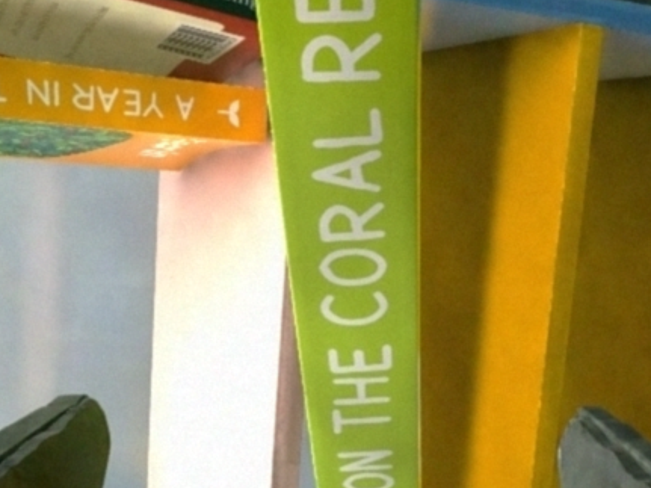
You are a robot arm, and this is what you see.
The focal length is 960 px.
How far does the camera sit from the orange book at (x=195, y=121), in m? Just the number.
0.386
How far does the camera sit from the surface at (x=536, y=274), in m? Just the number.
0.441
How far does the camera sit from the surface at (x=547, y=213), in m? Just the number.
0.436
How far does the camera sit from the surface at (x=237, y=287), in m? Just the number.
0.427
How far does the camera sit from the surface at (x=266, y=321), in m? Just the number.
0.393
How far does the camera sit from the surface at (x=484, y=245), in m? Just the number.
0.483
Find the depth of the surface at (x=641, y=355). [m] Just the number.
0.561
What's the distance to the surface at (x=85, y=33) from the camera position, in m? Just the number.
0.405
